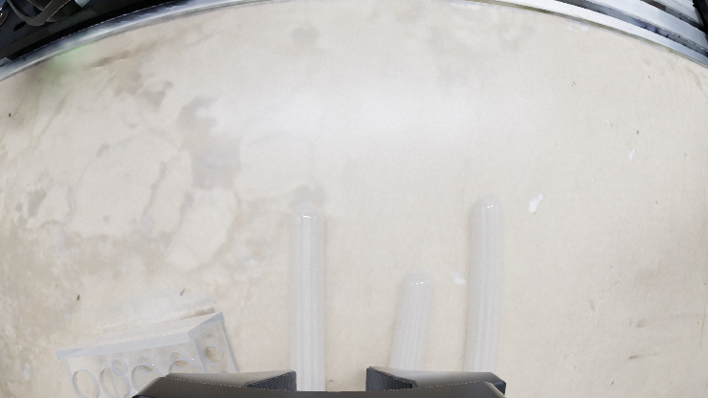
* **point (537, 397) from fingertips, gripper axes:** Right: 10.5 centimetres / down: 2.3 centimetres / forward: 0.8 centimetres.
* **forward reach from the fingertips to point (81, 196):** 2.2 centimetres.
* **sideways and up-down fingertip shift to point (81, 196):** Left: 13.4 centimetres / up: 7.9 centimetres.
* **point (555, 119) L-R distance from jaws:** Right: 11.4 centimetres.
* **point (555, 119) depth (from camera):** 14.2 centimetres.
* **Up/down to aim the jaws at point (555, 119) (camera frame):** Up.
